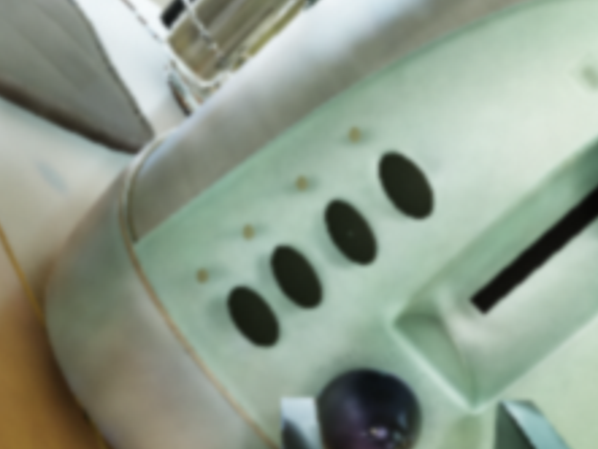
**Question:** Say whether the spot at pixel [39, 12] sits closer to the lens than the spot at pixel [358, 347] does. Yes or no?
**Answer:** No

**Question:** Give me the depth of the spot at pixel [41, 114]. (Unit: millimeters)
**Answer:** ~328 mm

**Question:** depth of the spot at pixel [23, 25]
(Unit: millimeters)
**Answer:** ~365 mm

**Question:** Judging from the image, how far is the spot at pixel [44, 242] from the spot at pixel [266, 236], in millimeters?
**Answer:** ~107 mm

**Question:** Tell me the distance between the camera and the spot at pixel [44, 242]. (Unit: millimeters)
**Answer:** ~261 mm

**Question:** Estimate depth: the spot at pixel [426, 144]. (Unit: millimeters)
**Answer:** ~179 mm

